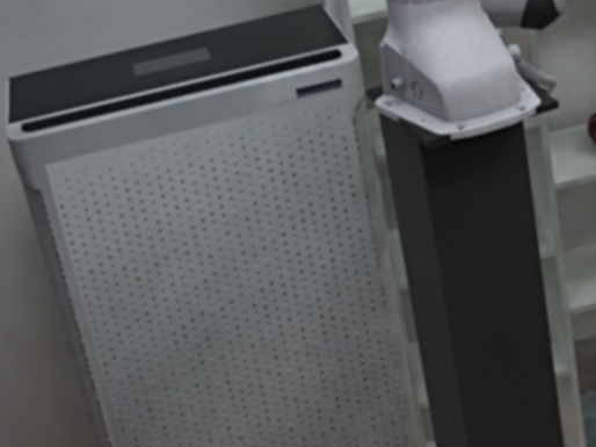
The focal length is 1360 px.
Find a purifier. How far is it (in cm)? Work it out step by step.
Location: (198, 348)
Opposite edges: (69, 352), (396, 298)
Size in the image = sqrt((396 - 69)^2 + (352 - 298)^2) = 331 px
Actual size: about 52.4 cm
Depth = focal length * actual size / size in the image = 1360 * 52.4 / 331 = 215.3 cm
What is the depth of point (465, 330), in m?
1.812
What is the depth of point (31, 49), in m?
2.358
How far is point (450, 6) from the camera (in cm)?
166.0
